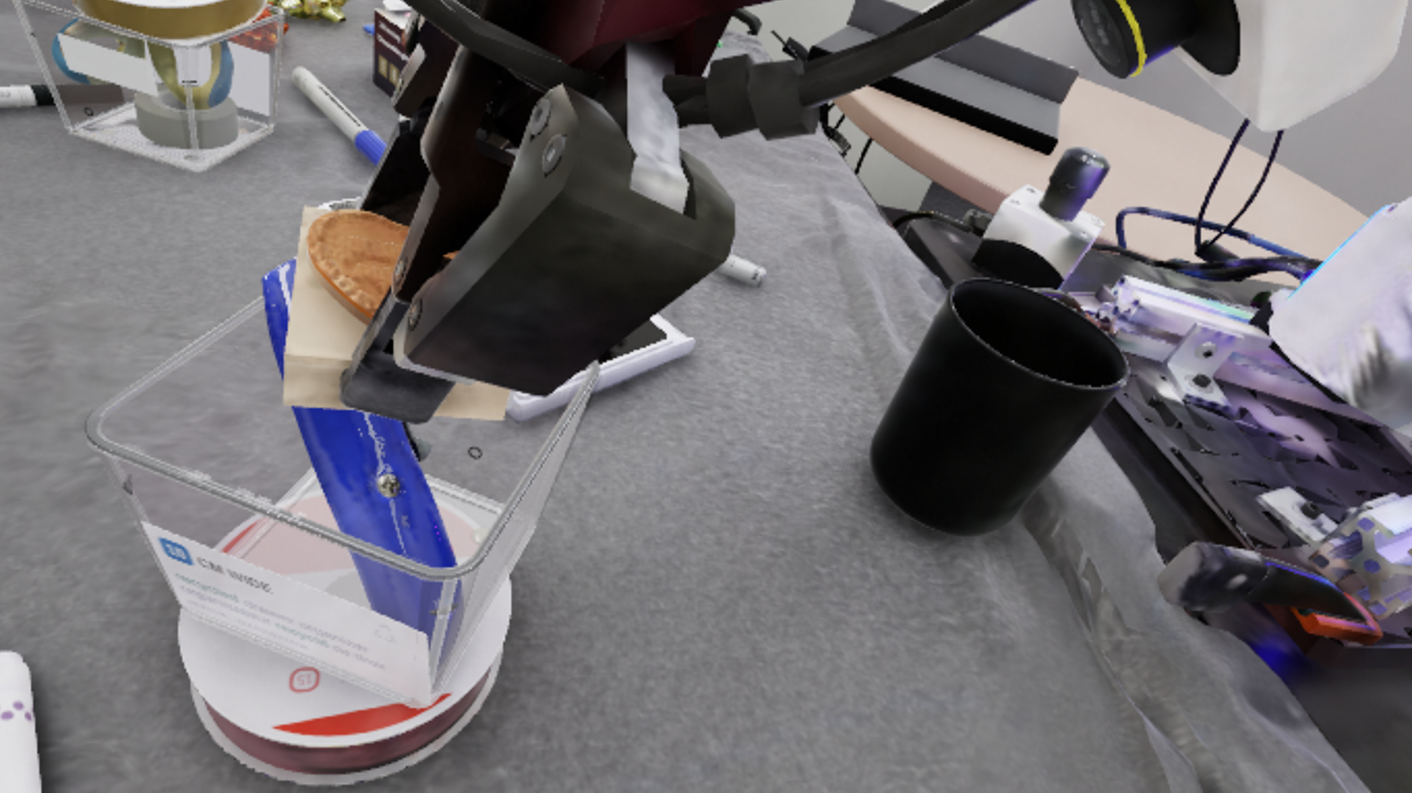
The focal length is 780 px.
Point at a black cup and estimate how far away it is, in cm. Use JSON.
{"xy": [978, 433], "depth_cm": 34.0}
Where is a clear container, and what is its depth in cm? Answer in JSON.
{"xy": [174, 104], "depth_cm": 43.3}
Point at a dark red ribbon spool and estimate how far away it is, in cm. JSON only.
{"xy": [297, 725], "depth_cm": 21.8}
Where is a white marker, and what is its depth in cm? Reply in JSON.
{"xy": [319, 94], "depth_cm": 56.3}
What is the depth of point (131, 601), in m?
0.261
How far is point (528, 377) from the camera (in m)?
0.141
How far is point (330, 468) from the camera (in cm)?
22.5
